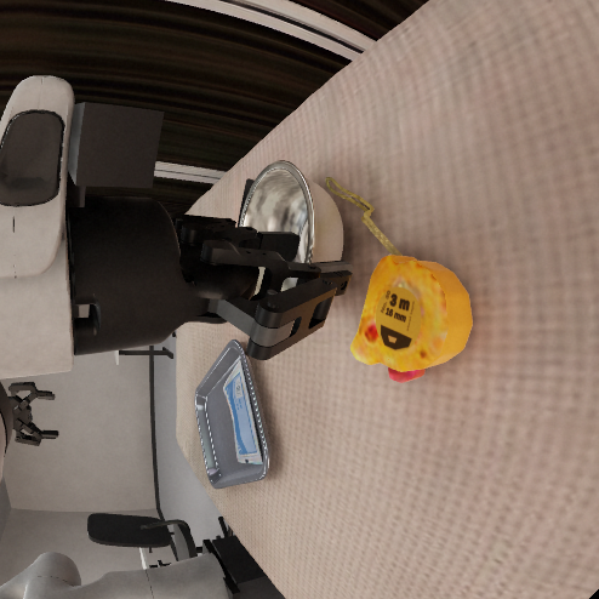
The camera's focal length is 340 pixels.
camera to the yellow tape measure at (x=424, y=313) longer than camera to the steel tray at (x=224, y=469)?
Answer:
No.
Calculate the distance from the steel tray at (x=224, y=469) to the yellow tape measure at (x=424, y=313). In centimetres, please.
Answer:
Around 46.4 cm, point to point.
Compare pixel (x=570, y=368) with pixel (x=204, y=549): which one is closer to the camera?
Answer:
Pixel (x=570, y=368), I think.
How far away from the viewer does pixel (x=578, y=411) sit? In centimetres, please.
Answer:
The camera is 12.3 cm from pixel (x=578, y=411).
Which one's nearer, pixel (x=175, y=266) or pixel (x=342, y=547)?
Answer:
pixel (x=175, y=266)
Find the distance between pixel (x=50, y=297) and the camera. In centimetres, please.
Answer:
8.9 cm or so.
